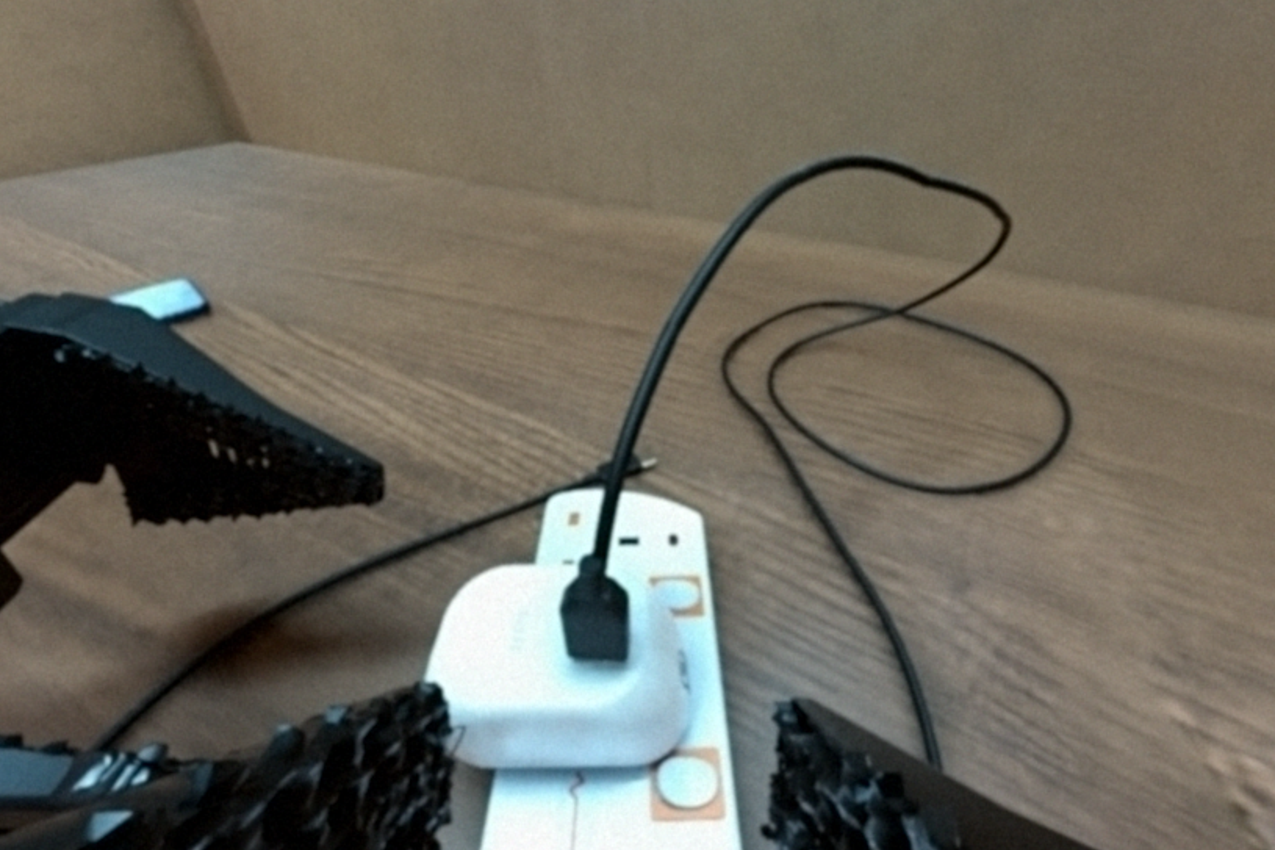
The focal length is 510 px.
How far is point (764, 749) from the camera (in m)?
0.16
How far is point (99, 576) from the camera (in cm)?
21.1
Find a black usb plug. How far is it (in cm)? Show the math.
Location: (589, 631)
Edge pixels: (558, 608), (630, 608)
Size in the image = 630 - 558 = 72 px
Real size ~ 1.6 cm
Depth = focal length * real size / size in the image = 510 * 1.6 / 72 = 11.3 cm
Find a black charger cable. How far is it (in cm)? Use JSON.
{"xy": [823, 168], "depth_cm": 14.1}
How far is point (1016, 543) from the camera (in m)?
0.22
